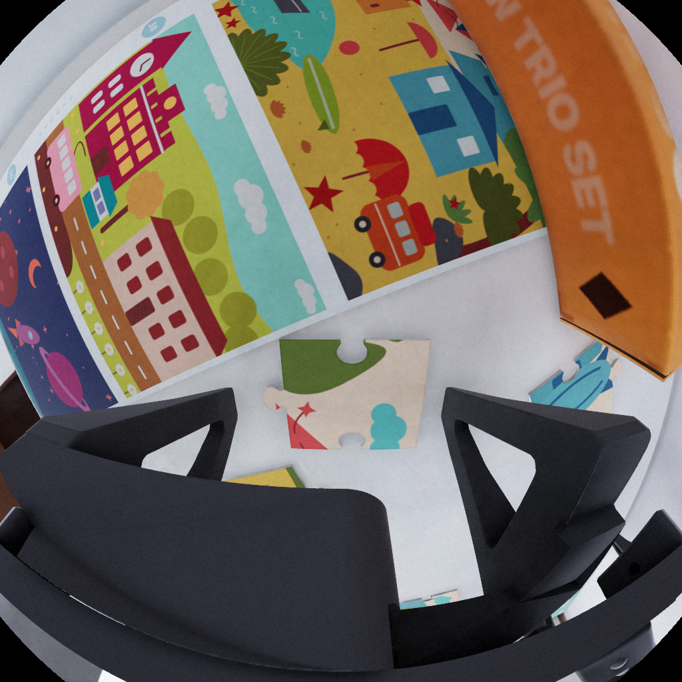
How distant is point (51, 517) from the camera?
24 millimetres

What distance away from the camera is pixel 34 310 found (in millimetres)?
112

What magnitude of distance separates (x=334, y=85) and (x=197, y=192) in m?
0.065

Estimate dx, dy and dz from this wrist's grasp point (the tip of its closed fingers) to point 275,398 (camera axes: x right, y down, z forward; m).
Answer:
(-0.027, 0.000, 0.009)

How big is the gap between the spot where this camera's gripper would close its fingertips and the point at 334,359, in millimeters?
17

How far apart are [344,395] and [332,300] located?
0.130 ft

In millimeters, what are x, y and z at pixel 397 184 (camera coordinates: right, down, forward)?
(20, -55, 95)

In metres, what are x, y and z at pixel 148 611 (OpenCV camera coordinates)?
(-0.019, 0.026, 0.016)

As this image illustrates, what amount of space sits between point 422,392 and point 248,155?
0.380 ft

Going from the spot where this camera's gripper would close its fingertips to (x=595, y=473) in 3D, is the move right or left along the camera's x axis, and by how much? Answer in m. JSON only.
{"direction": "right", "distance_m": 0.047}

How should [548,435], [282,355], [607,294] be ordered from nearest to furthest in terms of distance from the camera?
[548,435] < [607,294] < [282,355]

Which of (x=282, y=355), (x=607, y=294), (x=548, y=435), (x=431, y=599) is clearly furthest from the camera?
(x=431, y=599)

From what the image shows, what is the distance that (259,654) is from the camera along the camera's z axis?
1.4cm

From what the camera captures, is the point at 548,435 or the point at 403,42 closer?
the point at 548,435

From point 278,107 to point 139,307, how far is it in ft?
0.326

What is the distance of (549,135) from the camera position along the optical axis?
0.069m

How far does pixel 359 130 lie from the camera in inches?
3.49

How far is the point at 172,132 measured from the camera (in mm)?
87

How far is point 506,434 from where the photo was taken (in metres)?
0.067

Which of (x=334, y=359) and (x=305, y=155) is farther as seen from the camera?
(x=334, y=359)

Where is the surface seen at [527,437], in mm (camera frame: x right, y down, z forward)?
(43, 22, 58)

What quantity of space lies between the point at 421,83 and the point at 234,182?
8.0cm

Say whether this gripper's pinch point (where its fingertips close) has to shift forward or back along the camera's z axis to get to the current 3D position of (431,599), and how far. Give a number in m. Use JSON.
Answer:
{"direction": "forward", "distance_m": 0.086}

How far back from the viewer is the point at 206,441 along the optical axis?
9.7 centimetres

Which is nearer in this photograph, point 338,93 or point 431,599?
point 338,93

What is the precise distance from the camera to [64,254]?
10.2cm

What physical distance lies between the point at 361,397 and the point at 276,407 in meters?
0.037
